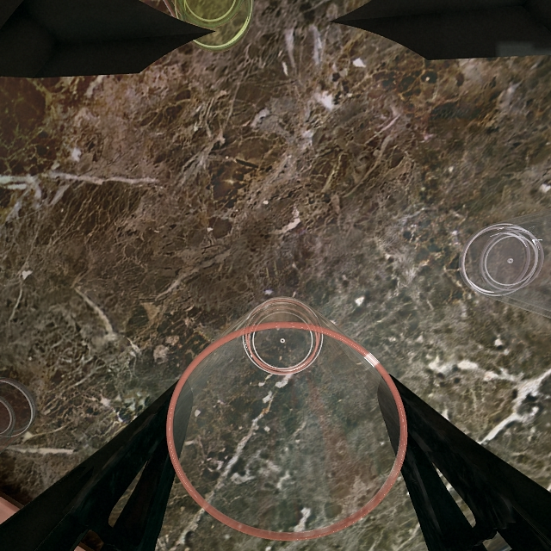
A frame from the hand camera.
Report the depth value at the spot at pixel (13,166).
0.15 metres
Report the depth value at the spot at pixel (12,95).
0.14 metres
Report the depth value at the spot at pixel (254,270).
0.15 metres
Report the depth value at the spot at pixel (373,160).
0.14 metres
